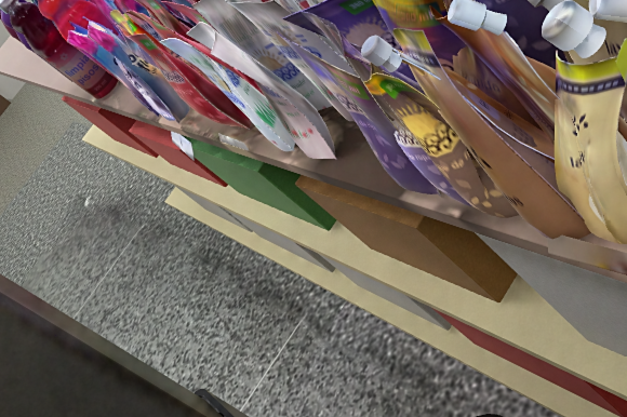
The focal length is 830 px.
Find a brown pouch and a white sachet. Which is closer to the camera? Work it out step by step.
Brown pouch: at (512, 174), depth ≈ 57.1 cm
White sachet: at (224, 78), depth ≈ 90.6 cm
Comparison: 57.1 < 90.6
Answer: brown pouch
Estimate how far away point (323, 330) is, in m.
2.071
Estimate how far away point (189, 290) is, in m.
2.625
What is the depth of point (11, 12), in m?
1.446
